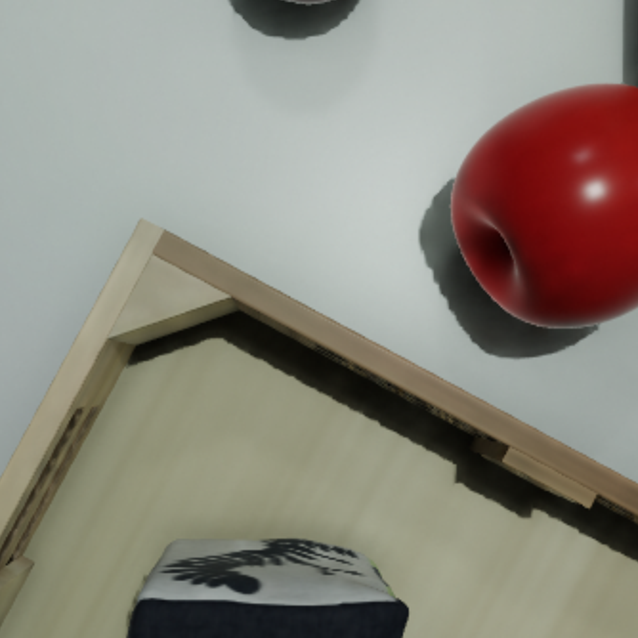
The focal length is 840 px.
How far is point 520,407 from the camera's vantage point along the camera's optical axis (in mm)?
312

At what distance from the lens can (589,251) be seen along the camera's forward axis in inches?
9.60

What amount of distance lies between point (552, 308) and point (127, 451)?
0.15 meters

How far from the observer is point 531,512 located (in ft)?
1.00

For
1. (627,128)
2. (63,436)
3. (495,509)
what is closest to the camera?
(627,128)

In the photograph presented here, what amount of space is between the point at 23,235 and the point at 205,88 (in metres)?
0.09

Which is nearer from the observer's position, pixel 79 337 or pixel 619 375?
pixel 79 337

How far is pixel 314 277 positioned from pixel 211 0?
10.9 centimetres

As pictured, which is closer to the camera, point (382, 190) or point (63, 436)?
point (63, 436)

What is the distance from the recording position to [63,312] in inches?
12.17

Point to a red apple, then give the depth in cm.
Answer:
[554, 222], 24.3 cm

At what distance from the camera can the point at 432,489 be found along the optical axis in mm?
303

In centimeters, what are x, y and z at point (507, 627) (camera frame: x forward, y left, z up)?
(30.1, -6.8, -11.1)

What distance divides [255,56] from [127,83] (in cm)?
4.8

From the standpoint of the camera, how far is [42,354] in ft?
1.01

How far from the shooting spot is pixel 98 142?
1.030ft

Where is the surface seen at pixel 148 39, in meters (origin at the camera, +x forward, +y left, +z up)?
(0.317, 0.063, 0.103)

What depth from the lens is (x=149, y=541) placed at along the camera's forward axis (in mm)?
298
